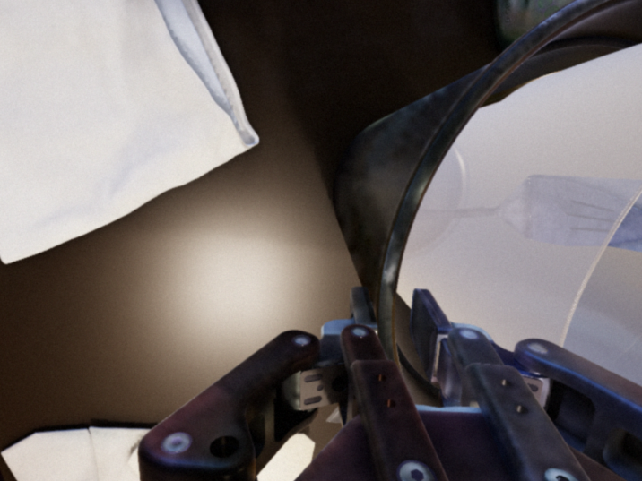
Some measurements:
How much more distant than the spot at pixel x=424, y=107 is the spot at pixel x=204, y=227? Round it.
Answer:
17 cm
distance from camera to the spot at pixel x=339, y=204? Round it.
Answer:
37 cm
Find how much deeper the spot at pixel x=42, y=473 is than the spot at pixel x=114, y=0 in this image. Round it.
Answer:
12 cm
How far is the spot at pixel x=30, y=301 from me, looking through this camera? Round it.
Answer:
39 cm
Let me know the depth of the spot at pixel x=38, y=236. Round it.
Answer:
36 cm
